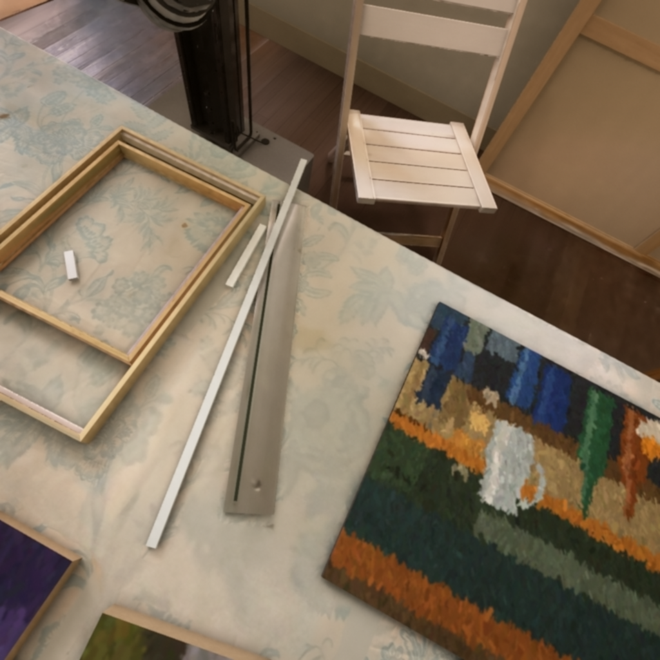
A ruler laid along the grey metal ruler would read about 15 inches.
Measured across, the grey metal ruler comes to 2 inches.
